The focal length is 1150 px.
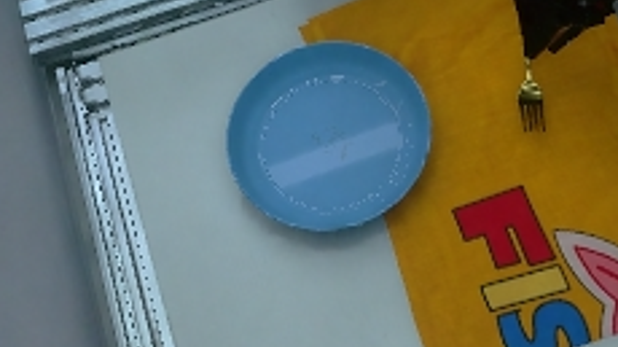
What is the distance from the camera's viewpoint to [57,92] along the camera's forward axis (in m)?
1.288

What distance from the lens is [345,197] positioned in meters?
1.108

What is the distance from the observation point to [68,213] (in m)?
1.171

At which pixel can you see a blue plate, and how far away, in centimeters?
[366,133], 113.1 centimeters

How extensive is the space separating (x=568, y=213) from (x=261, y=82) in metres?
0.326

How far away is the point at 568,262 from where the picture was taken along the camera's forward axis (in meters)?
1.059

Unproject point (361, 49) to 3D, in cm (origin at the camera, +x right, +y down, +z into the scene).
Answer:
(5.2, -12.3, 114.1)

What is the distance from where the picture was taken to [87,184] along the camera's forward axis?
120.2cm

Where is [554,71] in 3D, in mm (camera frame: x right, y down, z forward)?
(244, -102, 1138)

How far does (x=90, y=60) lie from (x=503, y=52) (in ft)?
1.442

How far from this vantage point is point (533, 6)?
1027 mm

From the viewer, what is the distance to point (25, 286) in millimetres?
916

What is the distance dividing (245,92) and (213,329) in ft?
0.769

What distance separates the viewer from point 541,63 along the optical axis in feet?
3.751
